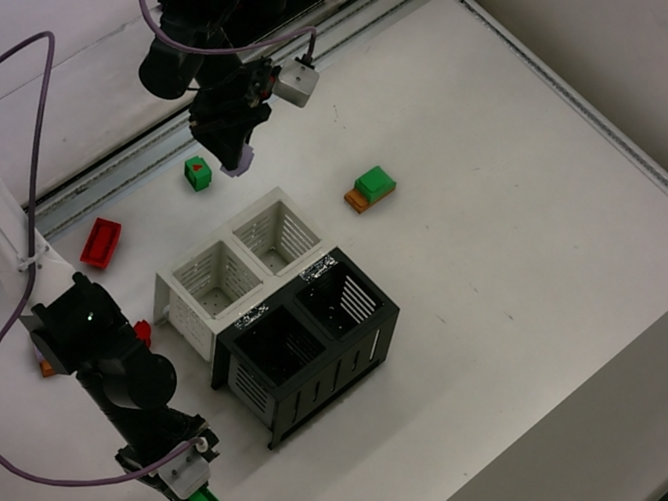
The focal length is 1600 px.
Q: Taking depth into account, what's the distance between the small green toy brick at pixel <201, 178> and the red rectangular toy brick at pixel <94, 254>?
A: About 0.17 m.
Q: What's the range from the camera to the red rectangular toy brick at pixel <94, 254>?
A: About 1.98 m.
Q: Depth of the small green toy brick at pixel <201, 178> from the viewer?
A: About 2.04 m.
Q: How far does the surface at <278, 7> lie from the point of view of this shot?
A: About 2.17 m.
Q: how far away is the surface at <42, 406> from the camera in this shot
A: About 1.89 m.
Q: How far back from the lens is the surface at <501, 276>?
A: About 2.05 m.
